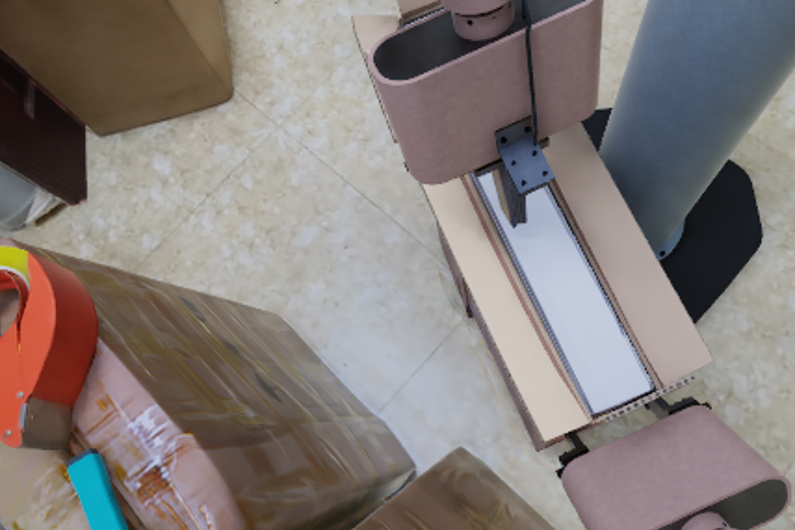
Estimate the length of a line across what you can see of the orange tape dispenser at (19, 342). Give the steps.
Physical size: about 18.5 cm
Edge pixels: (19, 249), (19, 448)
Size in the image = 448 - 249 = 199 px
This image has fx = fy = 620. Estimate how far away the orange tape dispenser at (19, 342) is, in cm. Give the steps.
Depth = focal length * physical size / size in the image = 620 * 18.5 / 199 = 57.6 cm
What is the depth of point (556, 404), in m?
0.528
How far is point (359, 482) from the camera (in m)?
0.851
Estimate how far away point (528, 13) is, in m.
0.365
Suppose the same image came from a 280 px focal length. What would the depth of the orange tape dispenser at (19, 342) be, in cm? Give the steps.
Depth = focal length * physical size / size in the image = 280 * 18.5 / 199 = 26.0 cm
